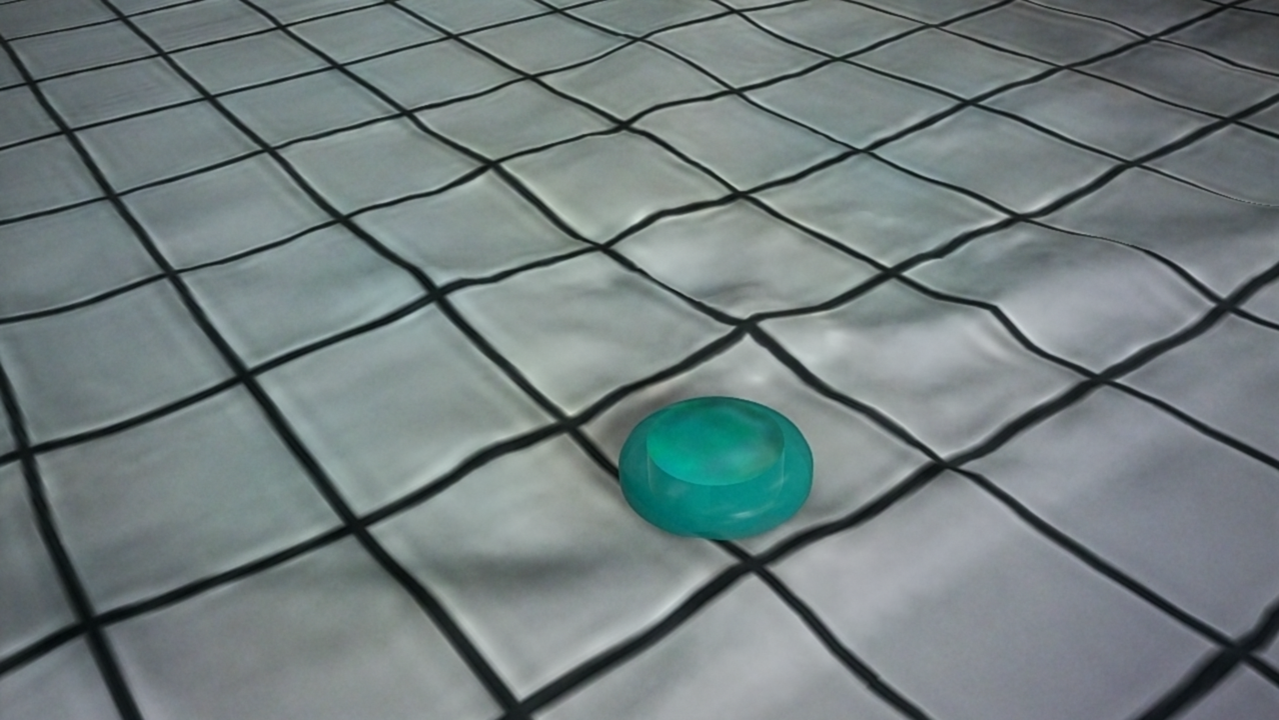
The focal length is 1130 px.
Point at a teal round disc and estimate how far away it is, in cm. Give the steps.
Location: (744, 444)
Edges: (618, 468), (813, 468)
Size in the image = 813 − 618 = 195 px
Real size ≈ 2.8 cm
Depth = focal length × real size ÷ size in the image = 1130 × 2.8 ÷ 195 = 16.2 cm
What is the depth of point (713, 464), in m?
0.162
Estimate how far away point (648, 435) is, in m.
0.170
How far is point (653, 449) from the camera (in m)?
0.167
